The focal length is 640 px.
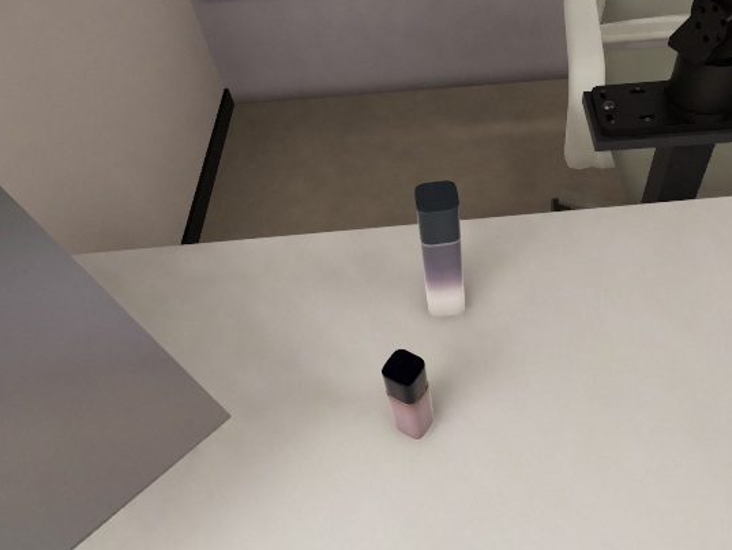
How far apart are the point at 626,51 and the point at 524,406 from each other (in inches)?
38.40

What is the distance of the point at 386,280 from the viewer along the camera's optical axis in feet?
1.793

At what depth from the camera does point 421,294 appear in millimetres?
532

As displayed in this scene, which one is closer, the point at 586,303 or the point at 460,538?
the point at 460,538

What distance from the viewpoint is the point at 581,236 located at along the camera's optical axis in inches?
21.41

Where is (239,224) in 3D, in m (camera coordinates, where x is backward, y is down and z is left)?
(-1.682, -0.129, 0.323)

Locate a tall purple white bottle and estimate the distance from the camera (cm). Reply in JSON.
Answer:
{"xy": [446, 262], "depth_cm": 46.1}

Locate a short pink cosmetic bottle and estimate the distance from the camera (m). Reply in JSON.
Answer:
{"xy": [413, 416], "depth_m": 0.423}

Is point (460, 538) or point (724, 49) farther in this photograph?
point (724, 49)

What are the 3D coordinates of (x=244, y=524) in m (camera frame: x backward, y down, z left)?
(-0.436, 0.169, 0.081)

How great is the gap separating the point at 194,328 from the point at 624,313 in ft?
1.159

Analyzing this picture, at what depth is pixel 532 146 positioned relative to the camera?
1704 millimetres

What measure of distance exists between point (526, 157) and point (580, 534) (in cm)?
140.5

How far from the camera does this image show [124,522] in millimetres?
451

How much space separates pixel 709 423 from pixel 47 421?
426 millimetres

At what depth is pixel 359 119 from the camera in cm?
188.0

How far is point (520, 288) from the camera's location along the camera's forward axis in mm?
520

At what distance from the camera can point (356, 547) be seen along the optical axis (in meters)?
0.414

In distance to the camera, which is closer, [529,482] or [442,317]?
[529,482]
